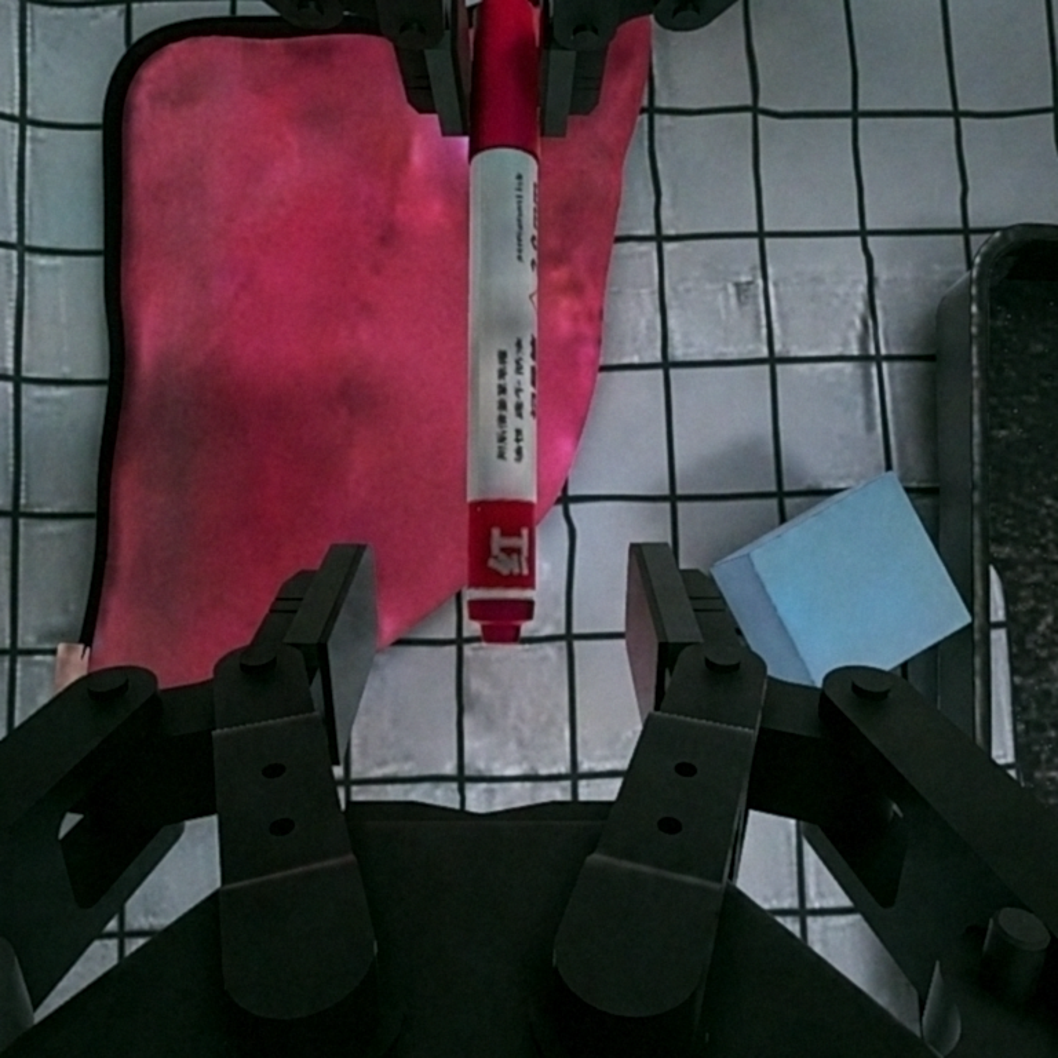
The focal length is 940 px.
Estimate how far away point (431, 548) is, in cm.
32.3
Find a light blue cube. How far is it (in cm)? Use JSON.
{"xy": [776, 586], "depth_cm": 27.9}
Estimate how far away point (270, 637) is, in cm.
14.4
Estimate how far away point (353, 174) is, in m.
0.331
